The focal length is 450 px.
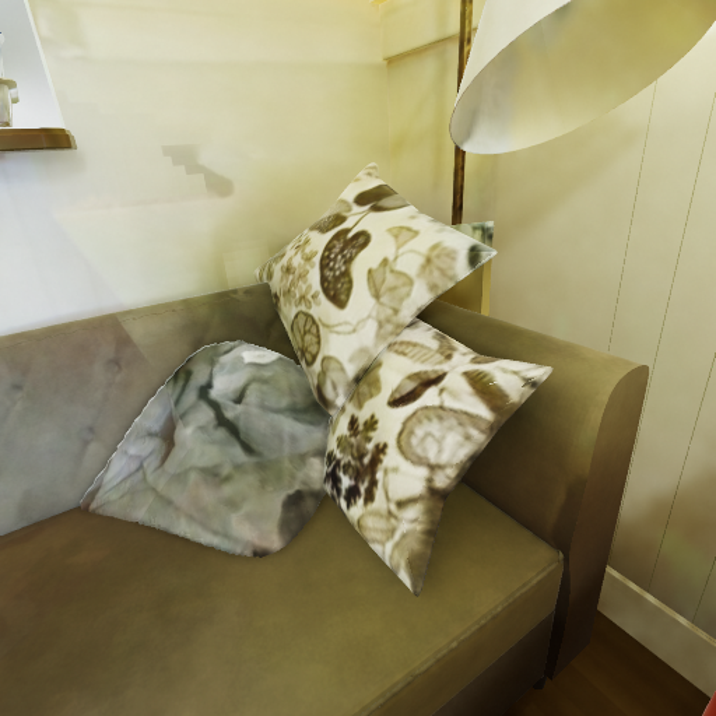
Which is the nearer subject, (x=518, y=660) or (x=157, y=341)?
(x=518, y=660)

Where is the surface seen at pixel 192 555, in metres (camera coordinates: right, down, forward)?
(-0.253, 0.302, 0.686)

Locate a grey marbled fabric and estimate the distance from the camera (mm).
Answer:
(248, 414), 845 mm

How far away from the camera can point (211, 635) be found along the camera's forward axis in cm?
56.6

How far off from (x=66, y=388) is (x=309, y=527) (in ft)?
1.694

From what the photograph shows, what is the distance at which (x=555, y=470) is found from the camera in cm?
64.2

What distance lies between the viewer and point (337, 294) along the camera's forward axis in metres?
0.827

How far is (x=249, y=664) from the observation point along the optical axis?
0.529 m

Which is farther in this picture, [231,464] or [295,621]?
[231,464]

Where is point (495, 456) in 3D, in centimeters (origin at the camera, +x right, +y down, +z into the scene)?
(22.5, 16.1, 73.5)

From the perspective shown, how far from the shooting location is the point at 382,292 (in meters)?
0.773

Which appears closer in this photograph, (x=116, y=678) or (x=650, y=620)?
(x=116, y=678)

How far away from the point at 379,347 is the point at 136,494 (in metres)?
0.497

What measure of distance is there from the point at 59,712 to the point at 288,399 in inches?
21.07

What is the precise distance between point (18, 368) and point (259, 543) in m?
0.530

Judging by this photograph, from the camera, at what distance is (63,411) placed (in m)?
0.823

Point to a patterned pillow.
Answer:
(411,474)

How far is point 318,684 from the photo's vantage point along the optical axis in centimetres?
50.9

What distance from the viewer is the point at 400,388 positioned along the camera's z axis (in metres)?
0.701
